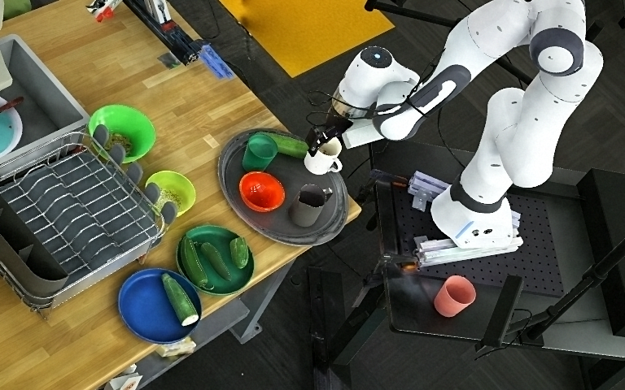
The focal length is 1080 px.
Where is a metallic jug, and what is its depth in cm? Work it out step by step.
Position in the image: (302, 209)
Edge pixels: (295, 224), (319, 186)
Apparent size = √((319 − 295)² + (224 − 186)²) = 45 px
Physical size ≈ 10.7 cm
Depth = focal length × physical size ÷ apparent size = 1080 × 10.7 ÷ 45 = 256.8 cm
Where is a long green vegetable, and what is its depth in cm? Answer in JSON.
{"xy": [189, 264], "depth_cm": 242.6}
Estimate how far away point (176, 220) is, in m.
2.525
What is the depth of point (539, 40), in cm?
216.4
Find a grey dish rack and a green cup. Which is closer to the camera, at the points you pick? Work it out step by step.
Grey dish rack: pixel (166, 217), depth ≈ 240.2 cm
Green cup: pixel (256, 152), depth ≈ 269.8 cm
Depths: 240.2 < 269.8
Closer: grey dish rack
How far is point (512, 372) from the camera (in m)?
3.566
